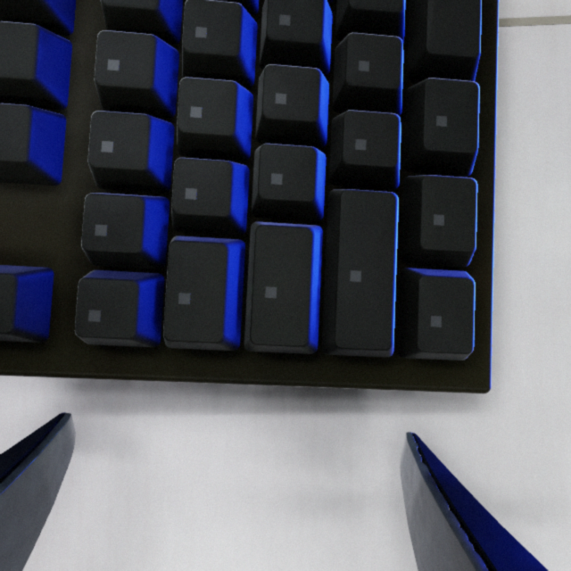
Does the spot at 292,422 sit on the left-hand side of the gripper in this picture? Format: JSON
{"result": false}
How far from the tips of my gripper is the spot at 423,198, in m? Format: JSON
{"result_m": 0.078}
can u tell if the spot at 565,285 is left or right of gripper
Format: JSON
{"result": "right"}
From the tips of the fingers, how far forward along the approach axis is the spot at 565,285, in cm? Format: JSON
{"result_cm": 3.0}
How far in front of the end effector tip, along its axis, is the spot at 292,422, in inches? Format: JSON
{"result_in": 0.5}
